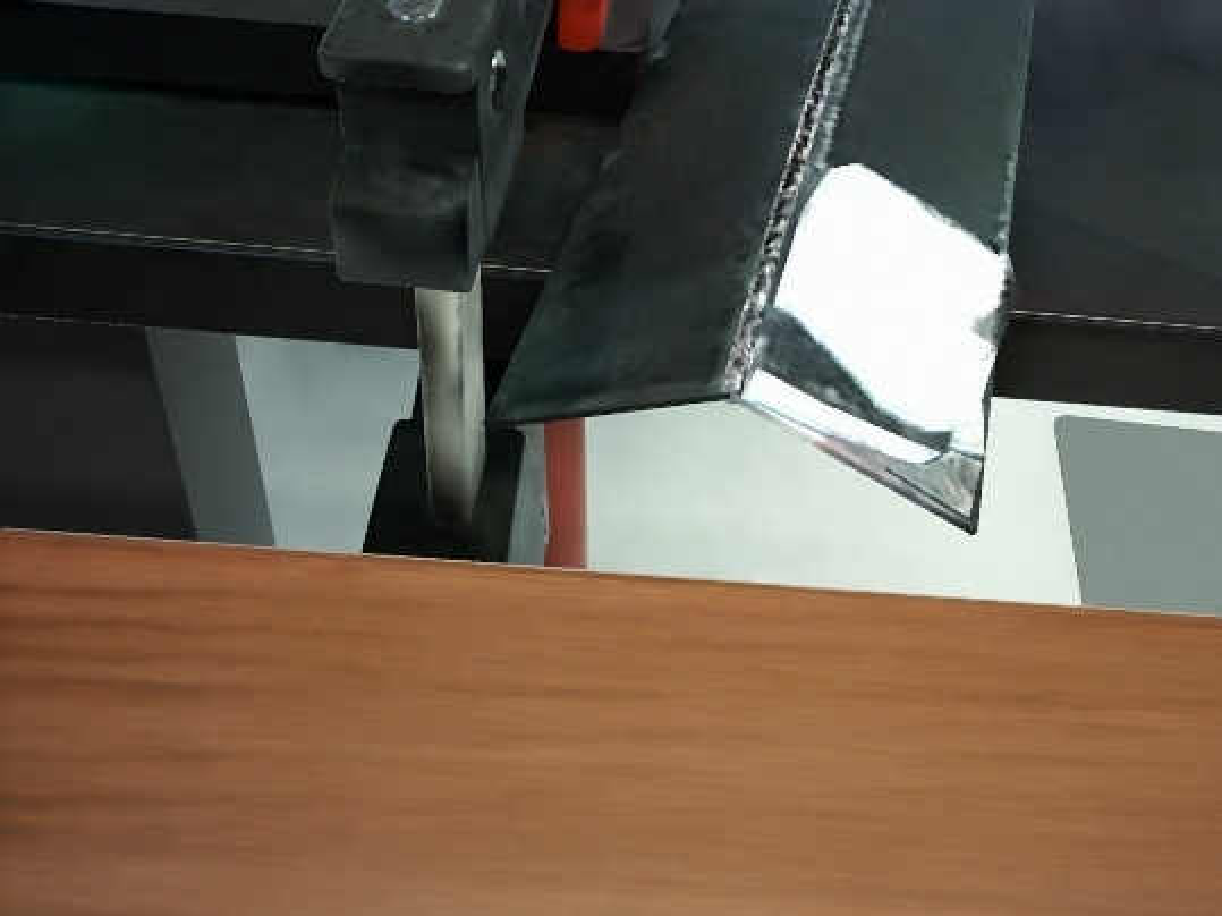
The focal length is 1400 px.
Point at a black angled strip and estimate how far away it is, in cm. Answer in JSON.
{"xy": [846, 277], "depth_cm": 18.0}
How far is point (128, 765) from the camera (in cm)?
9.7
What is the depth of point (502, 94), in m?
0.164
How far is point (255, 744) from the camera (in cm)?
9.9
